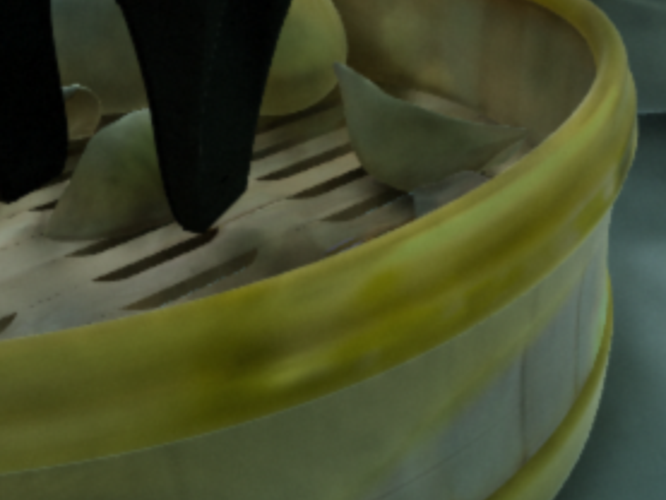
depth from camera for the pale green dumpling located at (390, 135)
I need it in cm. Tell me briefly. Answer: Estimated at 19.1cm.
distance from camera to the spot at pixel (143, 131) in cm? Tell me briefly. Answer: That's 19.4cm.
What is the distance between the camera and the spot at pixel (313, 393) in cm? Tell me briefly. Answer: Depth: 9.3cm.
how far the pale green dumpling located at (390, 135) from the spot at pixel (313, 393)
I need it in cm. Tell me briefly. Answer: Close to 10.8cm.
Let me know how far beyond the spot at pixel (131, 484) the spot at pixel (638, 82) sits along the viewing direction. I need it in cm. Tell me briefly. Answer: Around 17.4cm, I think.
